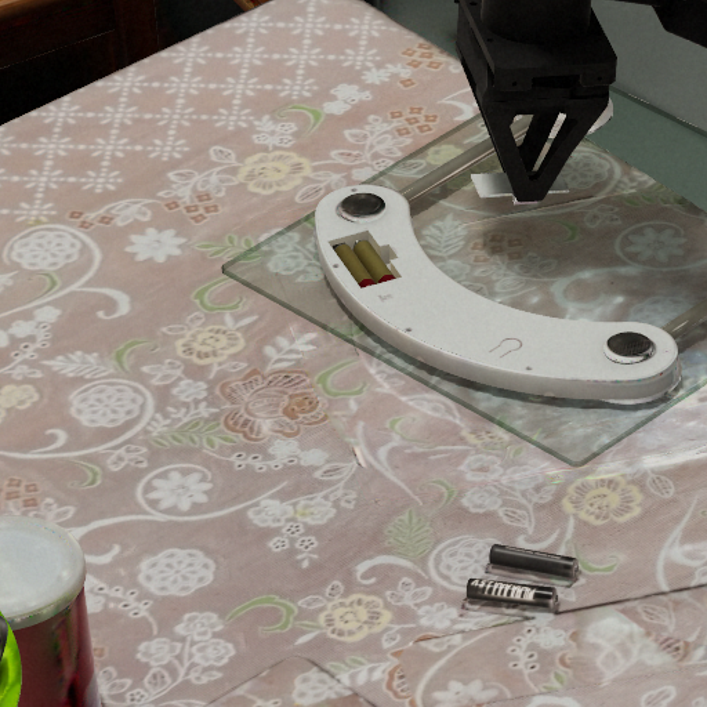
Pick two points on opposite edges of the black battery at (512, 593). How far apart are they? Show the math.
Actual size ≈ 4.5 cm
Opposite edges: (466, 588), (557, 598)
Apparent size = √((557 − 466)² + (598 − 588)²) = 92 px
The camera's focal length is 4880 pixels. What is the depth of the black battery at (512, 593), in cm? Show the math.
Distance = focal length × actual size / apparent size = 4880 × 4.5 / 92 = 238.7 cm
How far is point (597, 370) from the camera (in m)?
2.49
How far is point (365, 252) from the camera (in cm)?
259.1
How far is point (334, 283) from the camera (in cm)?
257.5
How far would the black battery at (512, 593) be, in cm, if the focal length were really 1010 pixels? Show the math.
Distance = focal length × actual size / apparent size = 1010 × 4.5 / 92 = 49.4 cm
